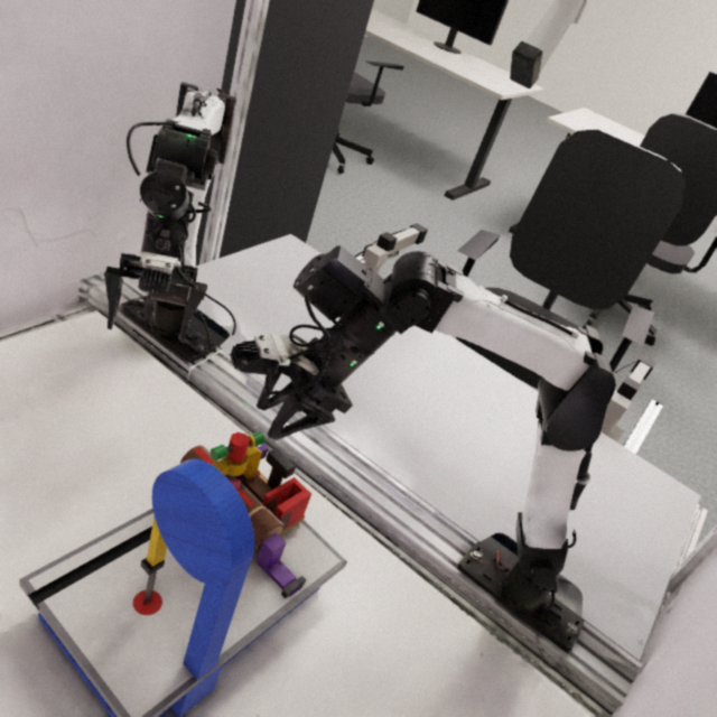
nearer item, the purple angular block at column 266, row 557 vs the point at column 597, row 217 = purple angular block at column 266, row 557
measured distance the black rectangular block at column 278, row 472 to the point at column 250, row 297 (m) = 0.65
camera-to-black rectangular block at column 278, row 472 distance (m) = 0.94
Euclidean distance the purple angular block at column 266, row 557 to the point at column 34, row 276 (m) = 0.72
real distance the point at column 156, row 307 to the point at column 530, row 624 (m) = 0.85
